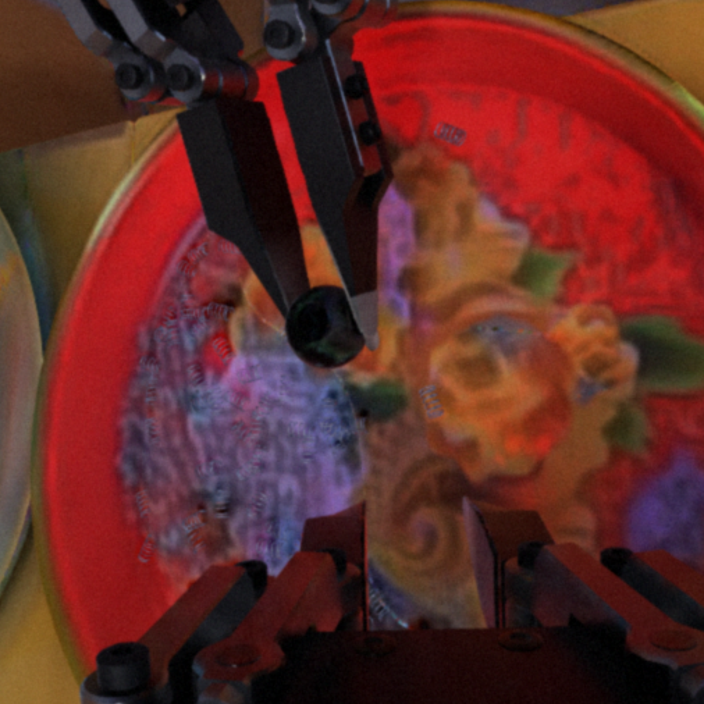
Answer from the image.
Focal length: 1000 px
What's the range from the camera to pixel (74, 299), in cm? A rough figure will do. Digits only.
31
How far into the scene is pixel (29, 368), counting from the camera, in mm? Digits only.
331
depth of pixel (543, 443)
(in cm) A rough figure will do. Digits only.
25
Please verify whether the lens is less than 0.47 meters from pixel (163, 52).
yep
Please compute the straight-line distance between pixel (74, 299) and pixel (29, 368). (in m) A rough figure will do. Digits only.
0.04
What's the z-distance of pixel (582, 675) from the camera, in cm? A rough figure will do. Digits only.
13
